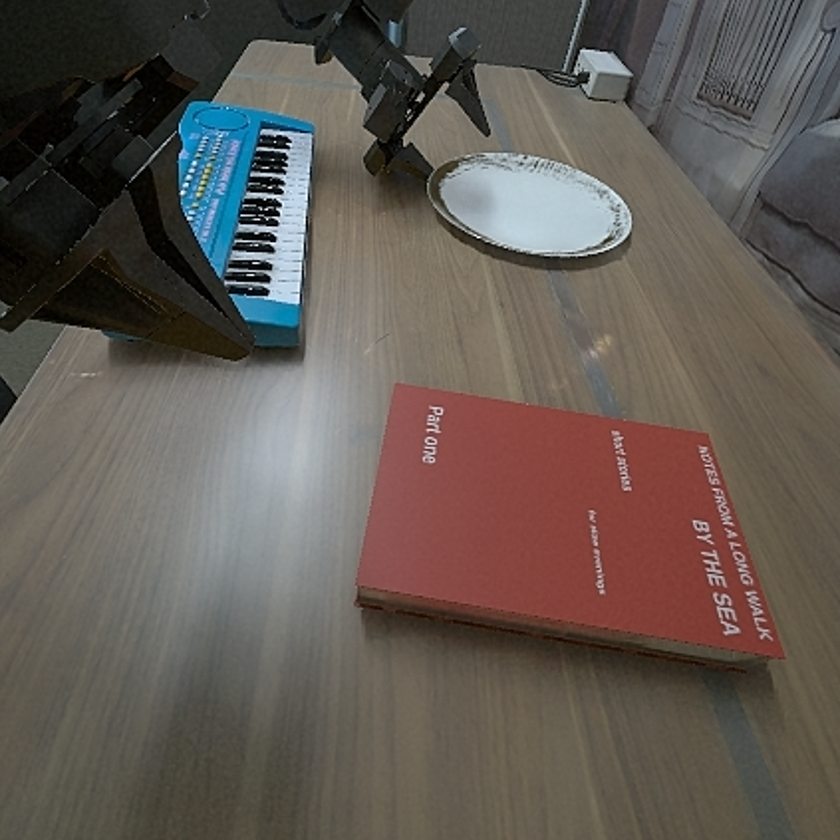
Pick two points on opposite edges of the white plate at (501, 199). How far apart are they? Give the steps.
Physical size ≈ 26.3 cm
Edge pixels: (427, 184), (631, 225)
Size in pixels = √((631 − 427)² + (225 − 184)²) = 208 px
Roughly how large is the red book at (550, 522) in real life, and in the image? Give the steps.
Physical size ≈ 23.8 cm
Edge pixels: (373, 492), (750, 557)
Size in pixels = √((750 − 373)² + (557 − 492)²) = 383 px
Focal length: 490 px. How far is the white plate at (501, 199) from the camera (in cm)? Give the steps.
Depth = focal length × physical size ÷ size in pixels = 490 × 26.3 ÷ 208 = 62.0 cm
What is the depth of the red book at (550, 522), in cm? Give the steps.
Depth = focal length × physical size ÷ size in pixels = 490 × 23.8 ÷ 383 = 30.4 cm
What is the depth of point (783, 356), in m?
0.492
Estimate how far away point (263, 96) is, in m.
0.806
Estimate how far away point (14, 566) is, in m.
0.296
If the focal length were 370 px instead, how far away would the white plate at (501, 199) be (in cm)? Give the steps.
Depth = focal length × physical size ÷ size in pixels = 370 × 26.3 ÷ 208 = 46.8 cm
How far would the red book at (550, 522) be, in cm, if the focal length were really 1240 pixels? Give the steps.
Depth = focal length × physical size ÷ size in pixels = 1240 × 23.8 ÷ 383 = 77.1 cm
